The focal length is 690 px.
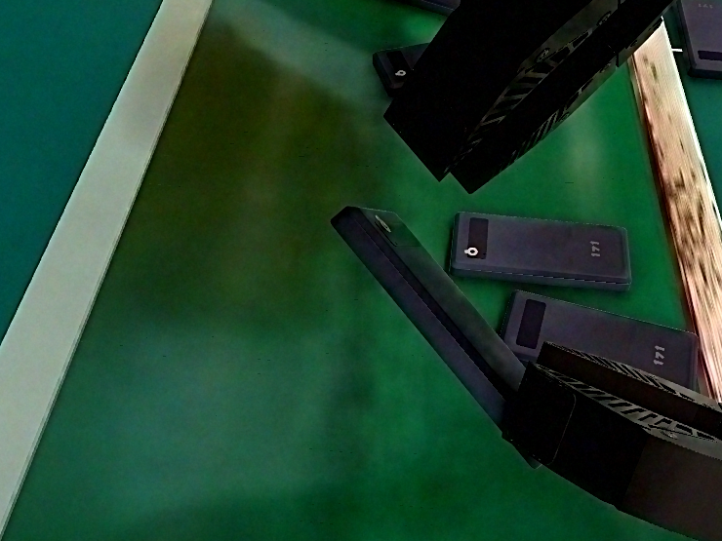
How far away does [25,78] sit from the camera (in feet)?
1.835

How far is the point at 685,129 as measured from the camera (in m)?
0.498

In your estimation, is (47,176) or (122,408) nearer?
(122,408)

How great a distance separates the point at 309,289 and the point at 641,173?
0.820 feet

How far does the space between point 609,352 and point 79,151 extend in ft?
1.236

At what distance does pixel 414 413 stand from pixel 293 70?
311 mm

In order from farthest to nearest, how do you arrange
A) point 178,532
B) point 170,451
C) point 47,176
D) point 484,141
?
1. point 47,176
2. point 170,451
3. point 178,532
4. point 484,141

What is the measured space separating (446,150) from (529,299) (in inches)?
8.28

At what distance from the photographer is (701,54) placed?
538mm

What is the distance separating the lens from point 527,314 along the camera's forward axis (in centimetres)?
39.2

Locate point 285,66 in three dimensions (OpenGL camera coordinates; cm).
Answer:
(-5.6, 16.0, -56.4)

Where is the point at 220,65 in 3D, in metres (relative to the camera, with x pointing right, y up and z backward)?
(-0.106, 0.159, -0.566)

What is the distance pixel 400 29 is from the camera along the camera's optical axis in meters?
0.591

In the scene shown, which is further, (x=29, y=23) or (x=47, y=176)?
(x=29, y=23)

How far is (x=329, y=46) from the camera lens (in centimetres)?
57.9

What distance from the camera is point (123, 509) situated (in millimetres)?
350

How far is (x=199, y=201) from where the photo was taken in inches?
18.75
